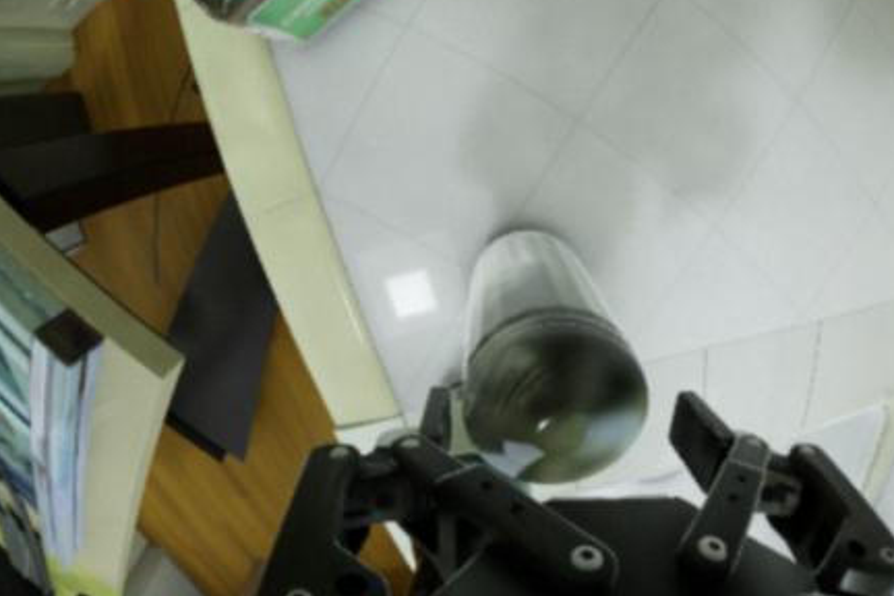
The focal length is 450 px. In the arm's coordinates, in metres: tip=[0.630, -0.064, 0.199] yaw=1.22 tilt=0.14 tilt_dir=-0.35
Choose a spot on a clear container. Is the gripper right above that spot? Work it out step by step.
Clear container: pixel (497, 284)
Going straight down, the gripper lands at: (531, 292)
Error right in the image ≈ -0.024 m
Error up in the image ≈ 0.032 m
Image right, in the arm's axes = (cos(yaw), sin(yaw)) = (cos(1.22), sin(1.22)) = (0.344, 0.939)
Image up, in the arm's axes = (-sin(yaw), cos(yaw)) = (-0.939, 0.344)
Move = error right × image right + error up × image up = -0.024 × (0.344, 0.939) + 0.032 × (-0.939, 0.344) = (-0.038, -0.012) m
Target = tip + move = (0.630, -0.064) + (-0.038, -0.012) = (0.592, -0.076) m
Length of the move = √((-0.038)² + (-0.012)²) = 0.040 m
Lined up (within 0.02 m)? 0.040 ≥ 0.02, so no
